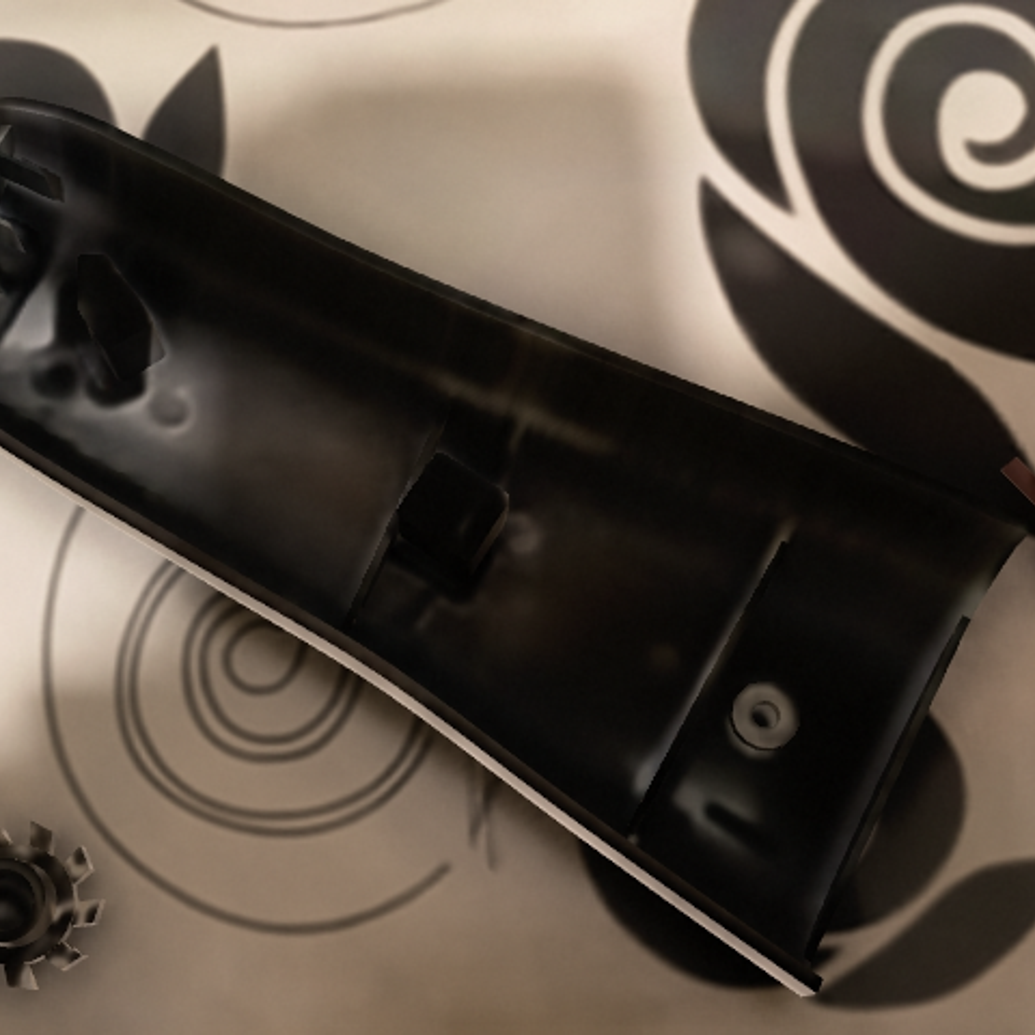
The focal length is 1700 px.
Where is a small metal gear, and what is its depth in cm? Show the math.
Pixel: (16, 921)
Opposite edges: (22, 845), (22, 987)
Apparent size = 987 - 845 = 142 px
Physical size: about 1.5 cm
Depth = focal length * physical size / apparent size = 1700 * 1.5 / 142 = 18.0 cm
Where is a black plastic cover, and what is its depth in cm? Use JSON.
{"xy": [716, 639], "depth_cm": 19.3}
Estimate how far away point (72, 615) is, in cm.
19.9
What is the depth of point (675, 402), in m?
0.183
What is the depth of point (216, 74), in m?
0.219
